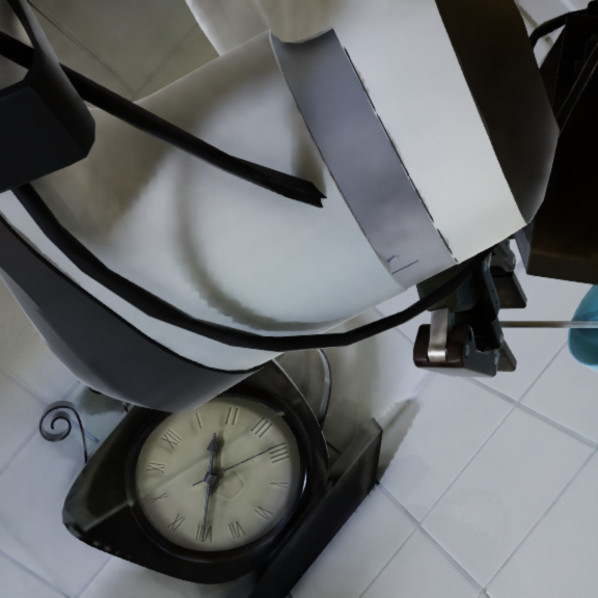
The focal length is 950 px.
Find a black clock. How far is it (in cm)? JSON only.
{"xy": [271, 463], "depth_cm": 75.0}
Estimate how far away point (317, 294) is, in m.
0.288
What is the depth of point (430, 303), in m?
0.318
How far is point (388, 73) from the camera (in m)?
0.267
